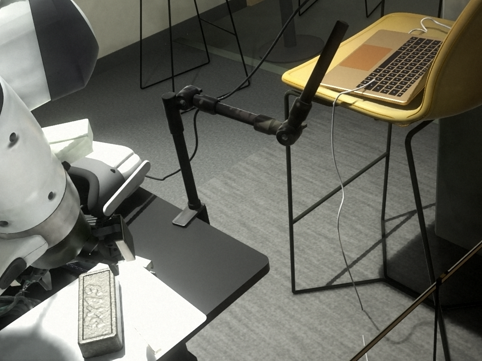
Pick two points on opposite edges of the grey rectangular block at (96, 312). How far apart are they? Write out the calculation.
Actual size ≈ 5.7 cm
Edges: (77, 314), (121, 311)
Apparent size = √((121 − 77)² + (314 − 311)²) = 44 px
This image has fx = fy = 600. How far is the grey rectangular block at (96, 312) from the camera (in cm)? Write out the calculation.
Distance = focal length × actual size / apparent size = 600 × 5.7 / 44 = 77.7 cm
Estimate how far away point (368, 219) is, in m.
2.101
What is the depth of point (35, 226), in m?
0.510
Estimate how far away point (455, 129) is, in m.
1.711
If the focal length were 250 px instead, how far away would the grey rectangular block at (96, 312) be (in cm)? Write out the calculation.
Distance = focal length × actual size / apparent size = 250 × 5.7 / 44 = 32.4 cm
